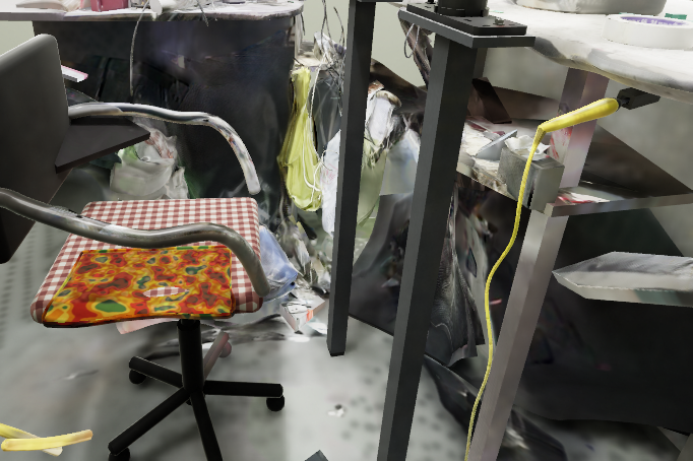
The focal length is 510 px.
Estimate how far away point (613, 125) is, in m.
1.28
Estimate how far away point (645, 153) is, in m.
1.20
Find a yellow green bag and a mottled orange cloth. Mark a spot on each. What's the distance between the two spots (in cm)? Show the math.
Yellow green bag: pixel (300, 156), depth ~ 150.2 cm
Mottled orange cloth: pixel (101, 286), depth ~ 82.9 cm
Gap across the image ~ 39.6 cm
Depth gap = 150.2 - 82.9 = 67.3 cm
Total distance = sqrt(gap across the image**2 + depth gap**2) = sqrt(39.6**2 + 67.3**2) = 78.1 cm
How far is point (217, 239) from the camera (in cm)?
73.4
